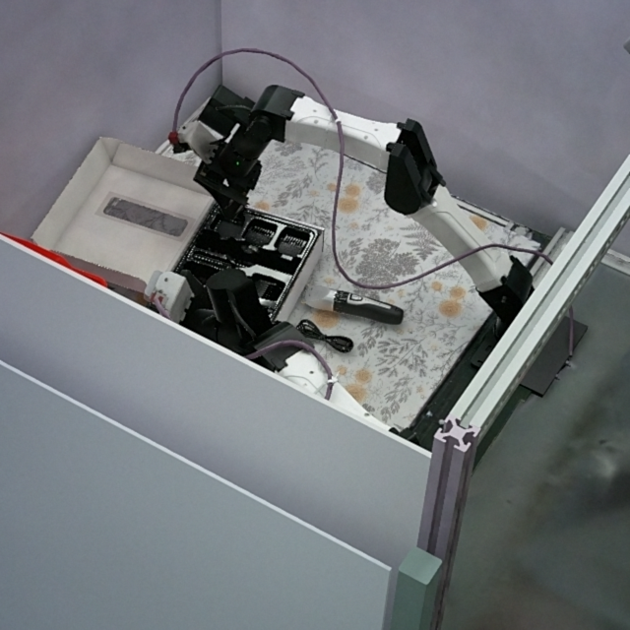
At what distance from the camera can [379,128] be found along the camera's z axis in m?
2.50

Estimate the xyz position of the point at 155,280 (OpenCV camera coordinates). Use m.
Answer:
(-0.221, -0.048, 2.179)

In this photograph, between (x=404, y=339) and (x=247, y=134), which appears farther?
(x=404, y=339)

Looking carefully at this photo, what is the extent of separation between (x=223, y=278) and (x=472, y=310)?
74.1 cm

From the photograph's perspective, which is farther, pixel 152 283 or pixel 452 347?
pixel 452 347

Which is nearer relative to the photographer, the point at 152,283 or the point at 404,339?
the point at 152,283

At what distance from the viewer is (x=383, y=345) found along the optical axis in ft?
8.90

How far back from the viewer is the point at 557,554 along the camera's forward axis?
245.6 cm

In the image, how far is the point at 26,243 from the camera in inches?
98.36

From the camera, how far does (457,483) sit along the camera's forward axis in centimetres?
136.4

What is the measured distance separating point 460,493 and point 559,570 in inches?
43.61

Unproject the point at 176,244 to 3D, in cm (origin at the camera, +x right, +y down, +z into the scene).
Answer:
(-24.3, -12.3, 276.3)

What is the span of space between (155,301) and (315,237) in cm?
72.5

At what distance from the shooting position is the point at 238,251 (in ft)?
9.19

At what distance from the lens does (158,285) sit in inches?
85.47

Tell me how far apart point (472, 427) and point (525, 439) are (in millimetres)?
1278

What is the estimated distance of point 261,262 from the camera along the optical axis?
279.6 cm
